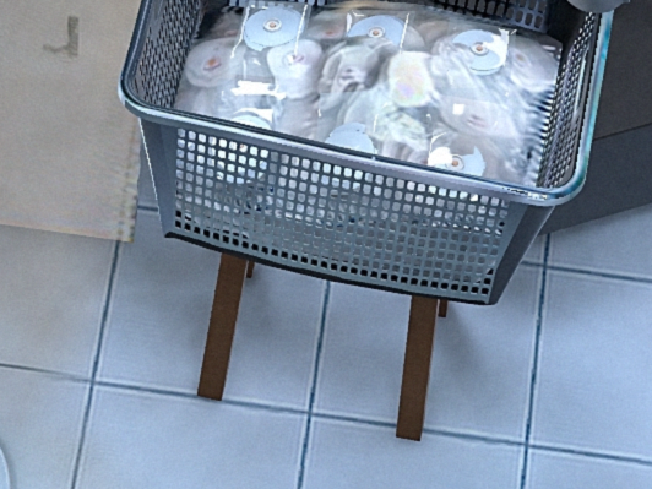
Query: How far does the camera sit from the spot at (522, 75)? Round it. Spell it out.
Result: four hundred sixty-three centimetres
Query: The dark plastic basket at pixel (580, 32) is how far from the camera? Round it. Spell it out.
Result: four hundred sixty-two centimetres
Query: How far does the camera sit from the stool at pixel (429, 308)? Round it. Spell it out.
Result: four hundred seventy-four centimetres
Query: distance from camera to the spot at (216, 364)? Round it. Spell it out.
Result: four hundred ninety-four centimetres
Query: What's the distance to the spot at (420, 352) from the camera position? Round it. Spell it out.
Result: four hundred eighty-three centimetres
